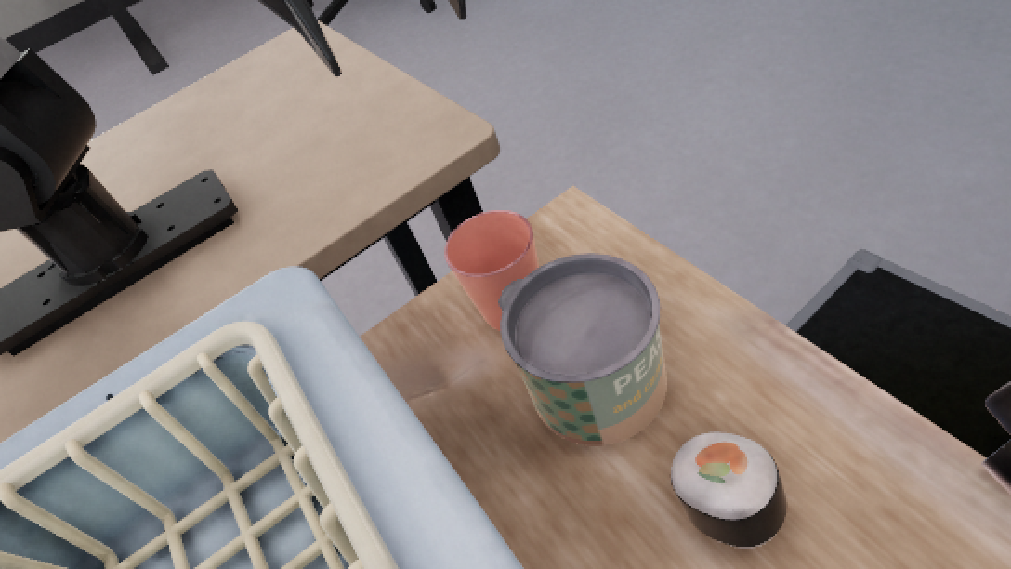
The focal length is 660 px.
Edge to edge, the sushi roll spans 4 centimeters.
